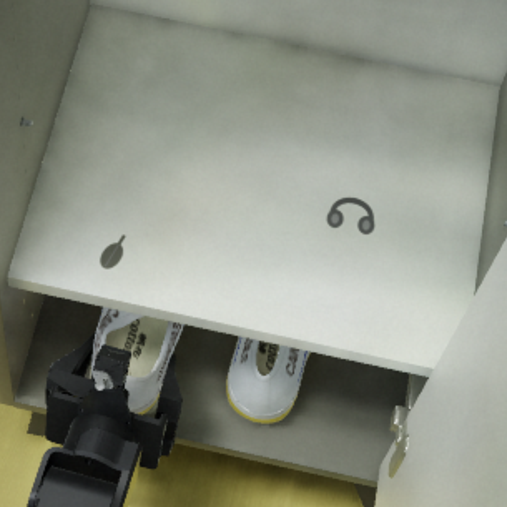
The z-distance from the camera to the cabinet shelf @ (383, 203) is 107 cm.
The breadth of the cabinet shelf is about 37 cm.
